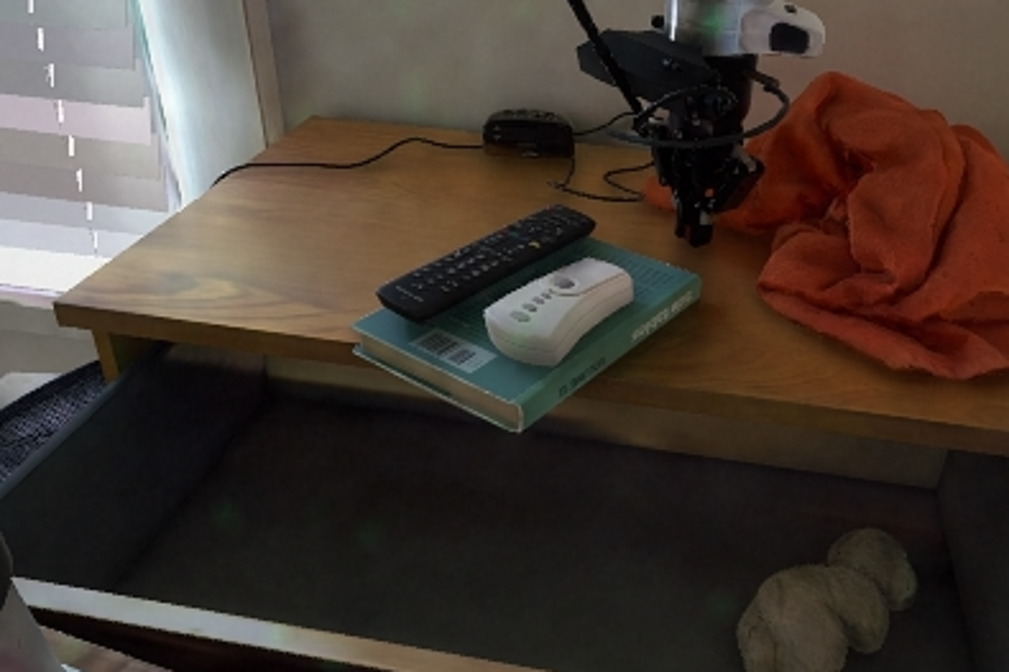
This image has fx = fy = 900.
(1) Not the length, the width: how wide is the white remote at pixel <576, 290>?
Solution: The span of the white remote at pixel <576, 290> from edge to edge is 55 mm.
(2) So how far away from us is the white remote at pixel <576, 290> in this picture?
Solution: The depth at the white remote at pixel <576, 290> is 641 mm.
